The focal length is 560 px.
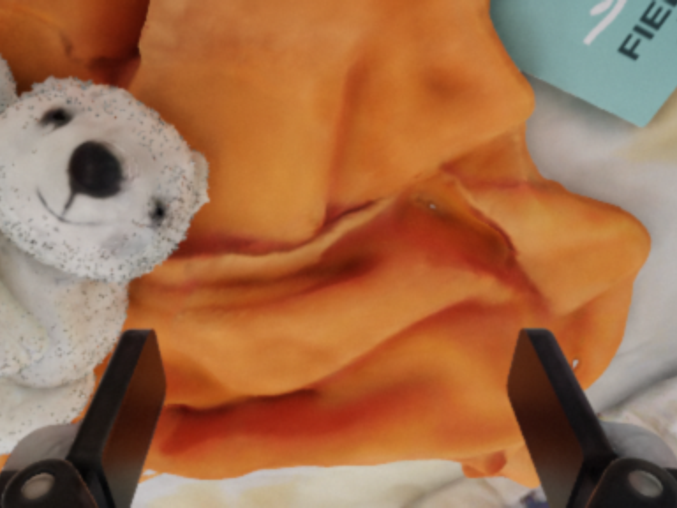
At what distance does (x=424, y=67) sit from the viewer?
240 mm

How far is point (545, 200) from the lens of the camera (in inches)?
12.13

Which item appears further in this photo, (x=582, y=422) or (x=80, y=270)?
(x=80, y=270)

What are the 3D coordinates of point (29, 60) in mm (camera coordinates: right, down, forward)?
(-112, -70, 201)

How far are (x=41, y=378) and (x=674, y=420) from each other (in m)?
0.437

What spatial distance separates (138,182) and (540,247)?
227 millimetres

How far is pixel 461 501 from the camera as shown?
1.604 feet

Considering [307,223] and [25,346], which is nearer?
[25,346]

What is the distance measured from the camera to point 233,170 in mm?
229

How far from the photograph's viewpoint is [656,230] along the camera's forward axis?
0.364 meters

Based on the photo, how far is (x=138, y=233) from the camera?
6.81 inches

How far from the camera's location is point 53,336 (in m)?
0.199

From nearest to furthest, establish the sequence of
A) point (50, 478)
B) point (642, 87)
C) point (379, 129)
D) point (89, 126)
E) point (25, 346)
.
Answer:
point (50, 478) → point (89, 126) → point (25, 346) → point (379, 129) → point (642, 87)

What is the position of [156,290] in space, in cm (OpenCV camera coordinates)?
(-7.9, 1.6, 24.2)

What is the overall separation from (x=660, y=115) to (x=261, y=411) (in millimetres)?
273

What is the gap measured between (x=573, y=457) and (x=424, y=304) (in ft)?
0.590

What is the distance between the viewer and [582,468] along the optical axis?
103 millimetres
